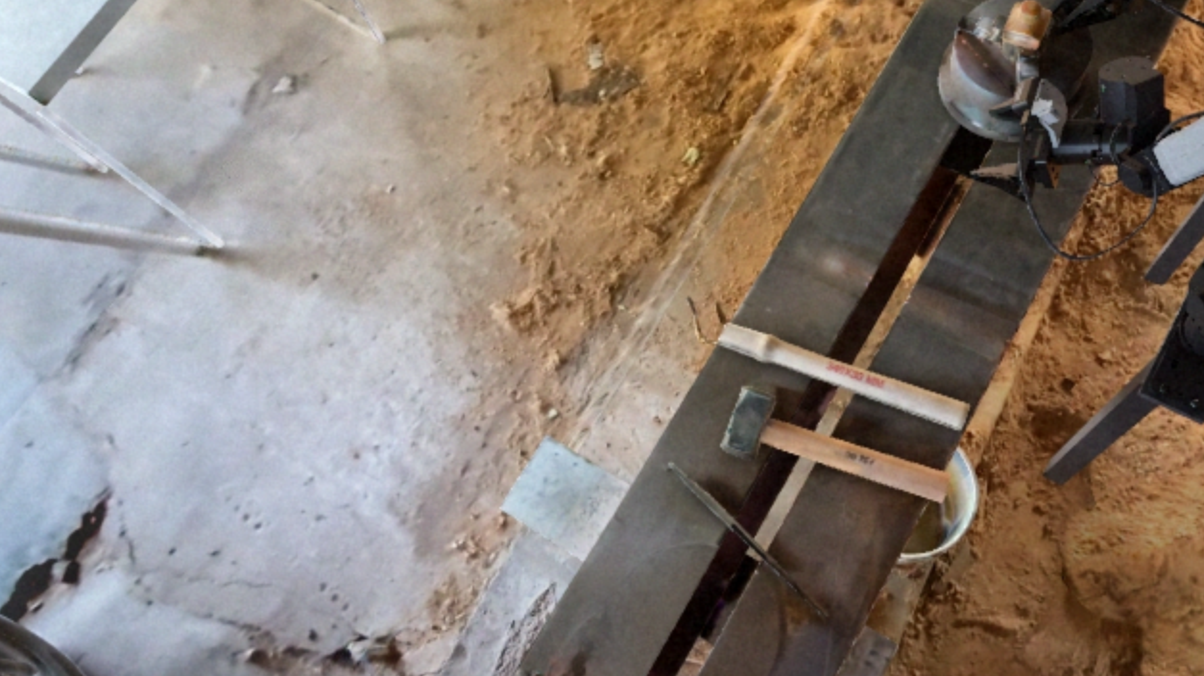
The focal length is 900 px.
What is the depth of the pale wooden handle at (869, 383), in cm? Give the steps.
True span: about 33.2 cm
Endpoints: (722, 332), (965, 417)
Span in the image = sqrt((965 - 722)^2 + (417 - 332)^2) = 257 px
Distance from the camera = focal length * true span / span in the image = 900 * 33.2 / 257 = 116.3 cm
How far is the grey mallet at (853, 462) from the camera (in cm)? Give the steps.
True span: about 28.0 cm
Endpoints: (731, 416), (944, 497)
Span in the image = sqrt((944 - 731)^2 + (497 - 416)^2) = 228 px
Distance from the camera = focal length * true span / span in the image = 900 * 28.0 / 228 = 110.5 cm
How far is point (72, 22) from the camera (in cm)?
192.6
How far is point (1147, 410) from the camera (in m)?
1.349
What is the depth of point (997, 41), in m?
1.239
